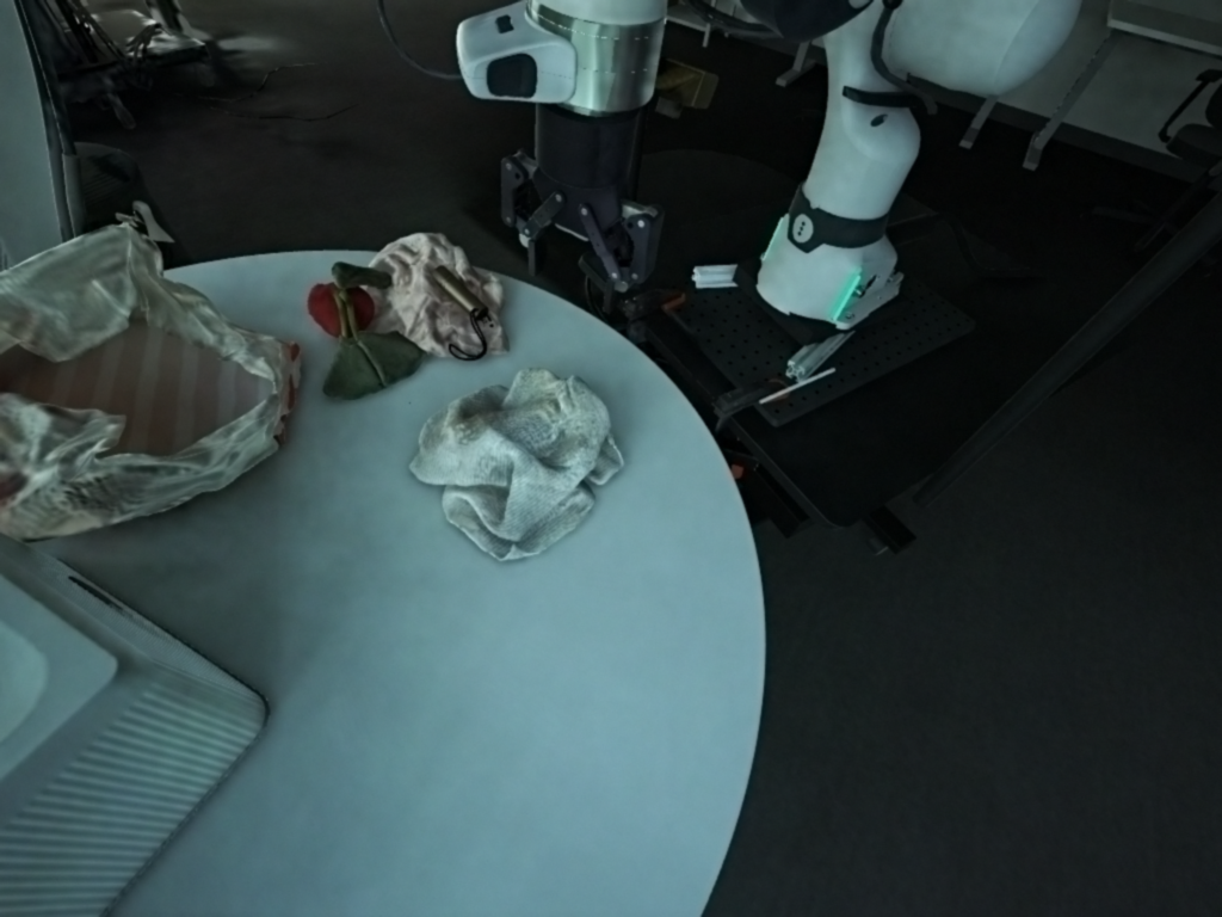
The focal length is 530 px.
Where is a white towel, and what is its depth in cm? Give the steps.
Pixel: (468, 447)
Edges: (445, 515), (600, 399)
Span in the image = √((600 - 445)² + (515 - 399)²) = 194 px
Physical span ≈ 20.8 cm
Depth = focal length × physical span / span in the image = 530 × 20.8 / 194 = 56.8 cm
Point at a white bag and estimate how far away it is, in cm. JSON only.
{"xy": [112, 351], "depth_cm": 64.5}
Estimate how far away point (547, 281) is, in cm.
206.5
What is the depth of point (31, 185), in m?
1.02
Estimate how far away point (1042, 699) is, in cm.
127.8
